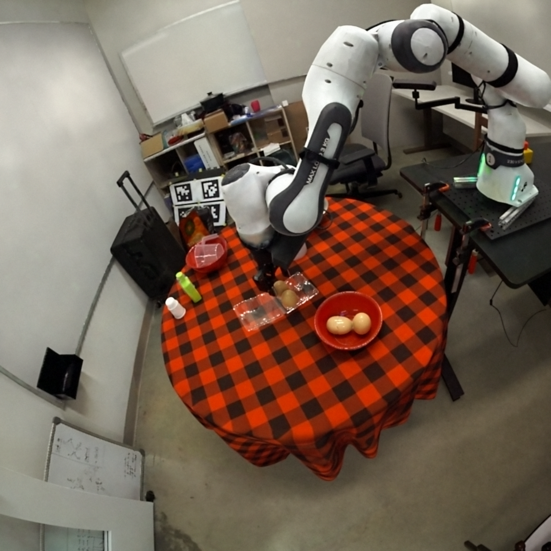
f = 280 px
Tell me the distance between the camera and the point at 211,460. Tell me briefly.
The point at 211,460 sits about 46.1 inches away.
Find out if the point at 488,426 is farther than 69 inches from the camera
Answer yes or no.
No
Is the clear plastic egg carton at 256,316 nearer than 14 inches to the camera or not? Answer yes or no.
No
how much farther is the point at 249,446 compared to the point at 422,340
Tell me briefly.
My estimate is 5.0 inches.
From this vantage point, how far off is the point at 351,169? Tell me briefly.
Its depth is about 67.9 inches.
Is the point at 543,186 nearer than 20 inches to the camera or not? Answer yes or no.
No
